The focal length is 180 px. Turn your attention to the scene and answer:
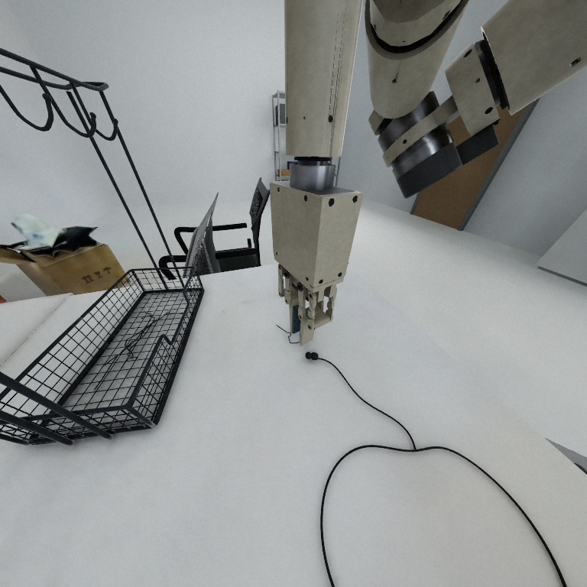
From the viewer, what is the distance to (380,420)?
204mm

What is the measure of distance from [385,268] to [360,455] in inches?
80.29

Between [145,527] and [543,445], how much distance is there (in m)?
0.38

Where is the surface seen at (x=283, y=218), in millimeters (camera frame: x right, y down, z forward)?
(-10, -71, 174)

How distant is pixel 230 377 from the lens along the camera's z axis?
0.786ft

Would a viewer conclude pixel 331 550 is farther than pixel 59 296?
No

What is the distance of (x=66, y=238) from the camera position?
1.20 metres

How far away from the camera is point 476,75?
7.65 inches

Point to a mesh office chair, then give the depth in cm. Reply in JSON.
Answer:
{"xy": [204, 250], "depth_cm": 77.7}

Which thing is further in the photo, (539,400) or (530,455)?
(539,400)

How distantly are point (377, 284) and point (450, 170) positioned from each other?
157.2 centimetres

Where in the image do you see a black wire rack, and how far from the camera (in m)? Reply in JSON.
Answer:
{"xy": [16, 422], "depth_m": 0.143}

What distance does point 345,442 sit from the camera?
188 millimetres

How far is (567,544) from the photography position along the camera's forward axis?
14.1 centimetres

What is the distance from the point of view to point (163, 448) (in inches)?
7.19

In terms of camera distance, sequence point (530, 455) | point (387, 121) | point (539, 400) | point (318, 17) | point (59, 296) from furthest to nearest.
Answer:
point (539, 400) > point (59, 296) > point (387, 121) > point (530, 455) > point (318, 17)

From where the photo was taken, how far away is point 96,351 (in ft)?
0.88

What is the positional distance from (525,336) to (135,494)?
2040mm

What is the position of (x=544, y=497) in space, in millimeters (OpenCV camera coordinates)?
(219, 178, 160)
